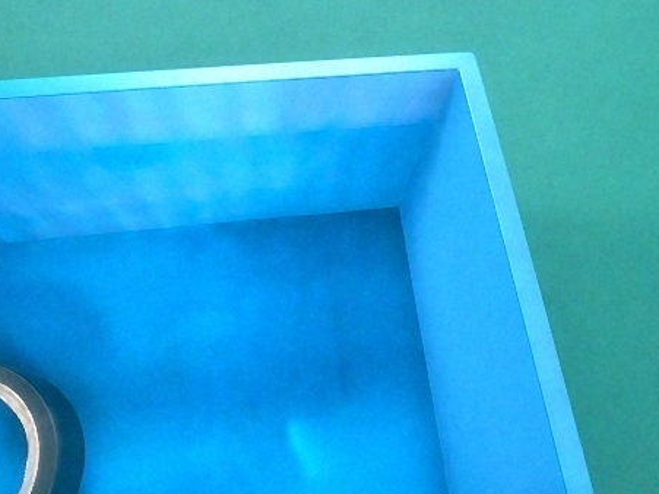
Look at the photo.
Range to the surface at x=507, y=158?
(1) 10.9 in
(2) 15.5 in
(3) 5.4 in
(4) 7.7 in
4
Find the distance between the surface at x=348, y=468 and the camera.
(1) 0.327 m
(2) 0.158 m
2
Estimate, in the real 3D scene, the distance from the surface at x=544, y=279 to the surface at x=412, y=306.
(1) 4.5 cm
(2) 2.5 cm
1
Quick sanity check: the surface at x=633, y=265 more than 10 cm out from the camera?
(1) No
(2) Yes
2
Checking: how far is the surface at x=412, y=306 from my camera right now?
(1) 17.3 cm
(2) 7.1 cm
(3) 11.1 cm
1
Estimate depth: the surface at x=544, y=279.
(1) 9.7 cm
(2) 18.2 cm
2
